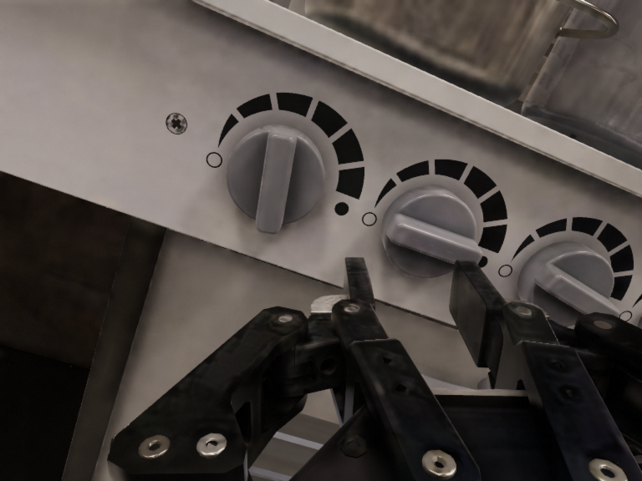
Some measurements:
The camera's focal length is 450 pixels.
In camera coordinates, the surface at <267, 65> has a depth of 17.2 cm.
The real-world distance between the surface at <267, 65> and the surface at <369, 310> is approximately 10.6 cm.
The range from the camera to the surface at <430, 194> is 18.2 cm.
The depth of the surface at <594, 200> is 20.0 cm.
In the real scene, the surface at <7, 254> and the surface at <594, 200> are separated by 54.5 cm, point to point.
